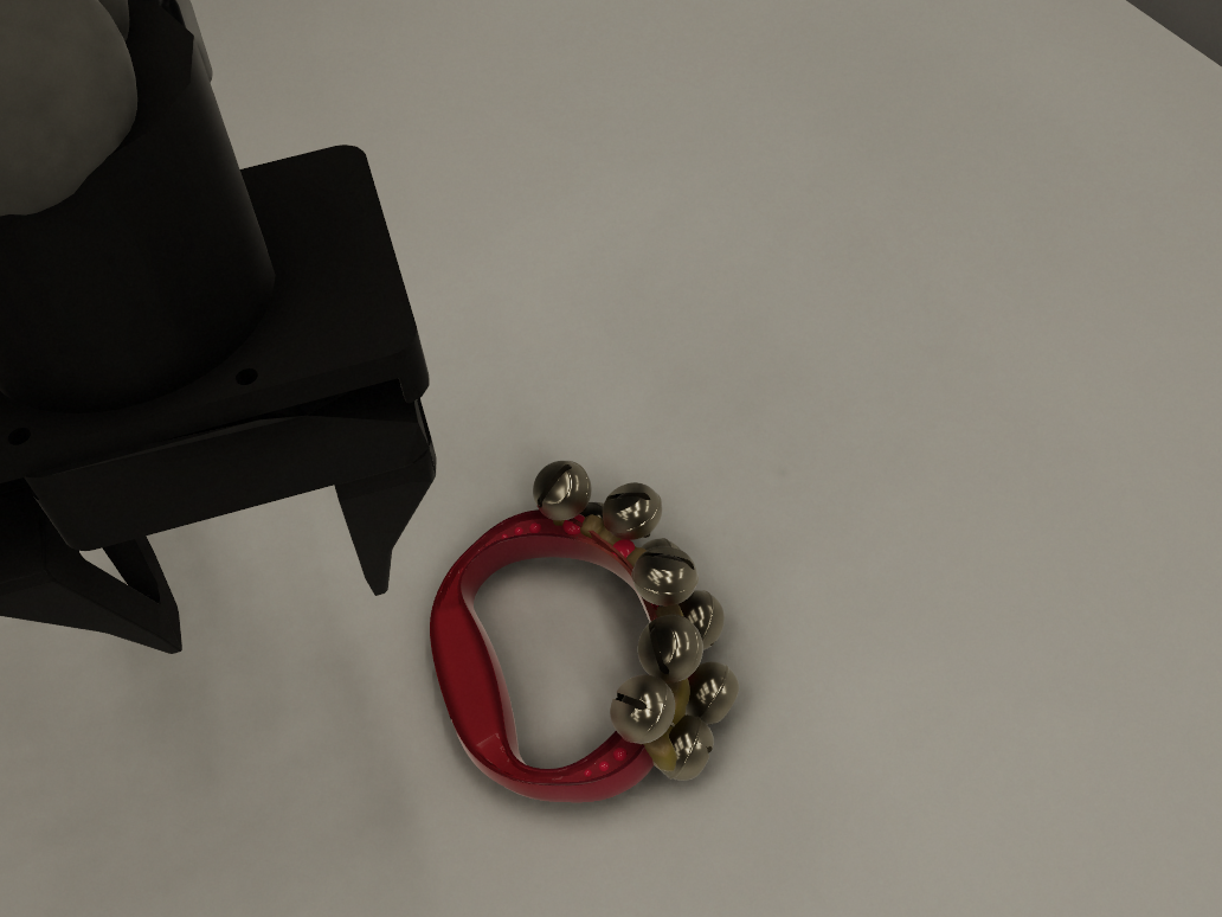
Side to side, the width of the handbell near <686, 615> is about nine centimetres.
